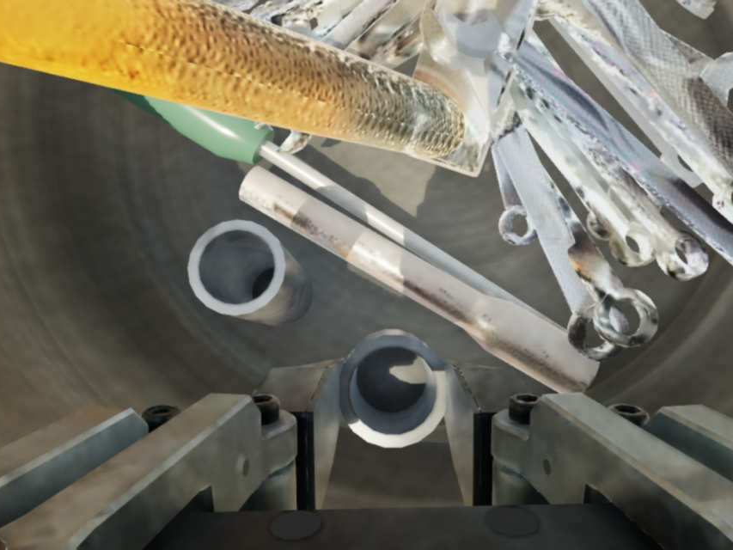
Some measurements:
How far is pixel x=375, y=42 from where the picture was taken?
The depth is 19.0 centimetres.
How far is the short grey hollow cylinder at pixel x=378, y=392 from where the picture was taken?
The depth is 14.3 centimetres.
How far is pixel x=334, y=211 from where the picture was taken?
The depth is 20.9 centimetres.
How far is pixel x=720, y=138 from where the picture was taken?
The depth is 17.3 centimetres.
